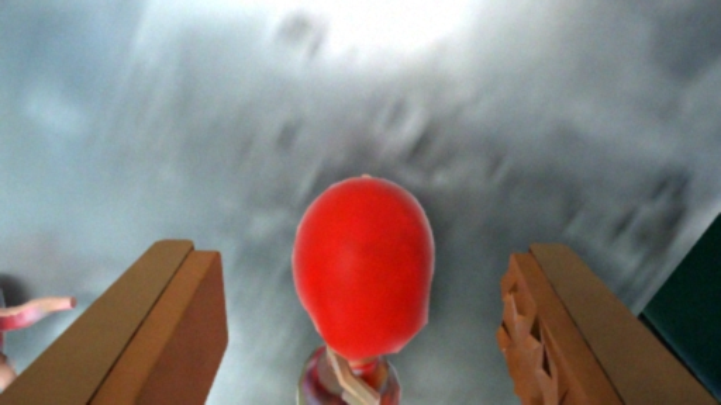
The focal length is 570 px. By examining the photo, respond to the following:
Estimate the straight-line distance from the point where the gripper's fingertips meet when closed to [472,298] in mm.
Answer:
25

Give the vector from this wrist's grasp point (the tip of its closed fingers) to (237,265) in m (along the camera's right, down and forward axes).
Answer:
(-0.018, -0.002, 0.017)

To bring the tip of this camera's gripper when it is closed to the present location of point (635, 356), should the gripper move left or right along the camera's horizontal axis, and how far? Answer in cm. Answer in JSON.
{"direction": "right", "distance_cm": 2.1}

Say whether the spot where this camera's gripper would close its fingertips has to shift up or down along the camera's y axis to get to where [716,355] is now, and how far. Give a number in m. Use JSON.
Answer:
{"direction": "down", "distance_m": 0.088}

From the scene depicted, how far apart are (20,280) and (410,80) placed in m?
0.063

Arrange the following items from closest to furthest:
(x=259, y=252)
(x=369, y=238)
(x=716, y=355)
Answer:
1. (x=369, y=238)
2. (x=259, y=252)
3. (x=716, y=355)

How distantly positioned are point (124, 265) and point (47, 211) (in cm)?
1.3

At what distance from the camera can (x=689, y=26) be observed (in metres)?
0.071

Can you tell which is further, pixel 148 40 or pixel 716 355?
pixel 716 355

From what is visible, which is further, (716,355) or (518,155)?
(716,355)

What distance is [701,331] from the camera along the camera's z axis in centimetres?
38.9

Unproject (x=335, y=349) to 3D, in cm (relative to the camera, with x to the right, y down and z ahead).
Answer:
(-0.3, 1.6, 6.3)

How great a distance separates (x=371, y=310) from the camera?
61 mm

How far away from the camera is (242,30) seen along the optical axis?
7.2cm

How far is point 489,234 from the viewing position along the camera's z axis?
0.263 feet

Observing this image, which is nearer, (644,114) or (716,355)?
(644,114)

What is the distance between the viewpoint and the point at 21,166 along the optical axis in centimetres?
7.8

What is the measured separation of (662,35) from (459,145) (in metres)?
0.028

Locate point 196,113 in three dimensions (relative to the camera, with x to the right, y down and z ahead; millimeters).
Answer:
(-22, -12, 75)

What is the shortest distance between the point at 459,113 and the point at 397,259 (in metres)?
0.024

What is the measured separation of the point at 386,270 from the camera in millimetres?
61

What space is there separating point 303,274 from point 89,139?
37 mm

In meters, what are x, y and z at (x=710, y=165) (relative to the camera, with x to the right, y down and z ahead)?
(0.046, -0.005, 0.076)

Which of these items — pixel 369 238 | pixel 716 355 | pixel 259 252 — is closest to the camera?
pixel 369 238

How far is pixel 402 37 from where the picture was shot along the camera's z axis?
0.235ft

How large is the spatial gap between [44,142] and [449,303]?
0.198ft

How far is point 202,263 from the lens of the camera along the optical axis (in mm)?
59
